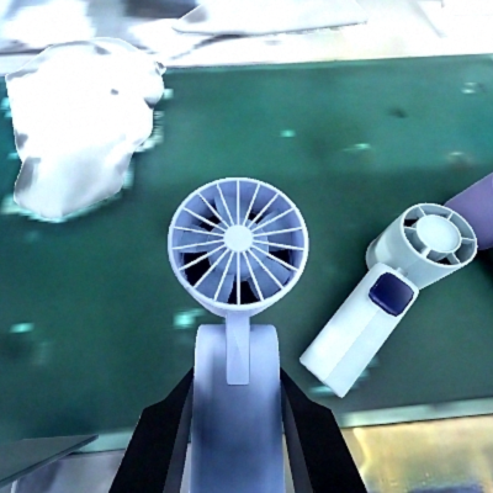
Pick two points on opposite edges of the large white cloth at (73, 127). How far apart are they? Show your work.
True size ~ 14.5 cm
Edge pixels: (13, 132), (152, 122)
Size in pixels = sqrt((152 - 13)**2 + (132 - 122)**2) = 139 px
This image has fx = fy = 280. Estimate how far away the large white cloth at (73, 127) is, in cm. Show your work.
Distance from the camera = focal length * true size / size in pixels = 280 * 14.5 / 139 = 29.2 cm
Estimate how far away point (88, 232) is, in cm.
25.6
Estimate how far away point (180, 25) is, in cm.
38.1
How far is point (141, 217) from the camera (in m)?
0.26
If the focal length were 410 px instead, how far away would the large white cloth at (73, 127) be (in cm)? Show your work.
Distance from the camera = focal length * true size / size in pixels = 410 * 14.5 / 139 = 42.8 cm
